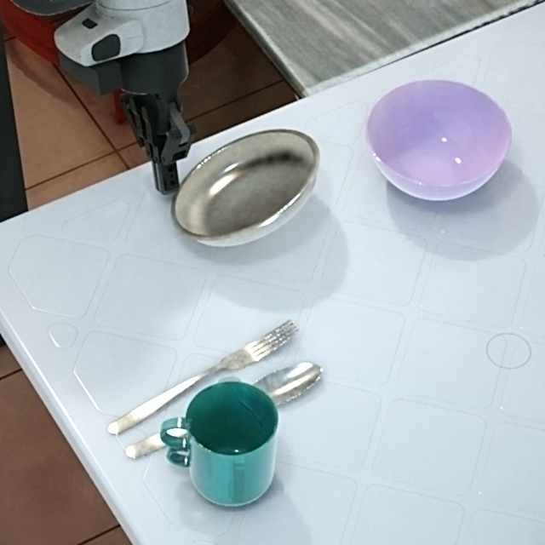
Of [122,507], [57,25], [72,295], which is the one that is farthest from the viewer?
[57,25]

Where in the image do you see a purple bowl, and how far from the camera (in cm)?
(404, 128), 230.3 cm

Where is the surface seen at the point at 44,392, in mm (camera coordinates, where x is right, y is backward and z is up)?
(-222, -2115, -117)

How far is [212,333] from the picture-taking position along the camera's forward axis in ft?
7.079

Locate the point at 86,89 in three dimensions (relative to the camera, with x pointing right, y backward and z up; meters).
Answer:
(-0.292, -3.413, 0.287)

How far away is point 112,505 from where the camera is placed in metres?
2.043

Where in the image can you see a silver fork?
[118,427]

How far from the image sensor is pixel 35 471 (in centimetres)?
296.8

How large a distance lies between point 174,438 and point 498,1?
728mm

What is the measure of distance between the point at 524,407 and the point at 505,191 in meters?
0.280

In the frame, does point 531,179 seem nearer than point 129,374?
No

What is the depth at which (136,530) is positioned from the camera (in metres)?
2.011

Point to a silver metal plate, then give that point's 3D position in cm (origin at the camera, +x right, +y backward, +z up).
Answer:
(250,167), at (-2.3, -227.9, 11.0)

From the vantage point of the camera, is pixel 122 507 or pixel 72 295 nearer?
pixel 122 507

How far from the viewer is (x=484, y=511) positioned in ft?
6.658

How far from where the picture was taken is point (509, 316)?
217.7cm

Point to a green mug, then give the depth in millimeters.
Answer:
(242,419), 2040 millimeters

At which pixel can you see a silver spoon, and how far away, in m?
(299,379), 2.116 m

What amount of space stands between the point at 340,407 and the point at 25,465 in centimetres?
97.0

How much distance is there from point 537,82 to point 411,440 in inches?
19.89

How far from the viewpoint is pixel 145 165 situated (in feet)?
7.543

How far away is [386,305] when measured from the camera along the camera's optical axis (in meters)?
2.184
